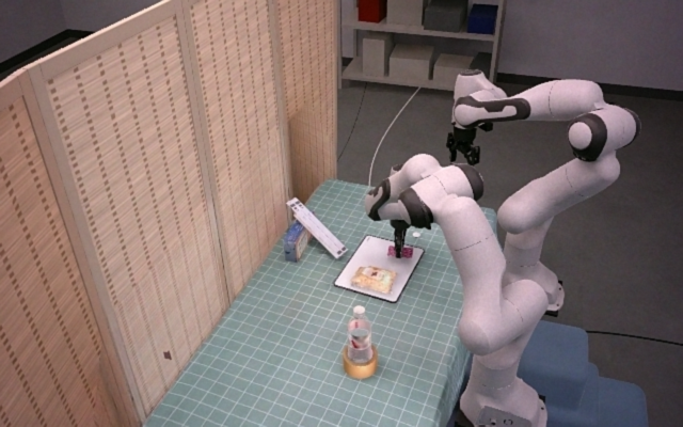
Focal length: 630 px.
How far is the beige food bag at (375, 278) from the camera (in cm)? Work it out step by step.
Physical size ~ 12.7 cm
Endpoints: (355, 273), (392, 283)
Apparent size = sqrt((392 - 355)**2 + (283 - 273)**2) = 38 px
Depth = focal length * physical size / apparent size = 630 * 12.7 / 38 = 210.6 cm
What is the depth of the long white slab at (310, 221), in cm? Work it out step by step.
Physical size ~ 26.7 cm
Endpoints: (289, 200), (342, 253)
Apparent size = sqrt((342 - 289)**2 + (253 - 200)**2) = 75 px
Depth = focal length * physical size / apparent size = 630 * 26.7 / 75 = 224.3 cm
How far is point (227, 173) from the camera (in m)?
1.865
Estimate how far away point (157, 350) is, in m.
1.669
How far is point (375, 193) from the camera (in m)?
1.836
